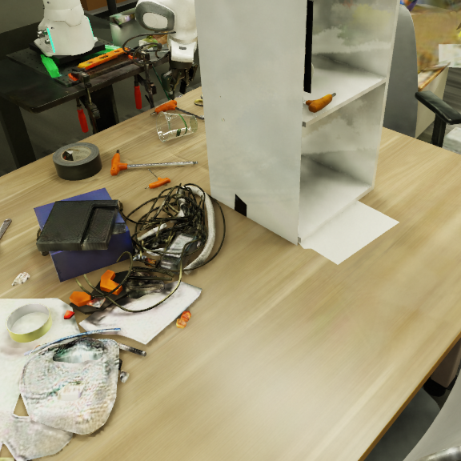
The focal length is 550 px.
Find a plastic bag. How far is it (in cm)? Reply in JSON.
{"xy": [58, 382], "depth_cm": 97.4}
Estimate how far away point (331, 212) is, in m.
1.340
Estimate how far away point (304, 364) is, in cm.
100.8
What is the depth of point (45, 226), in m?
1.185
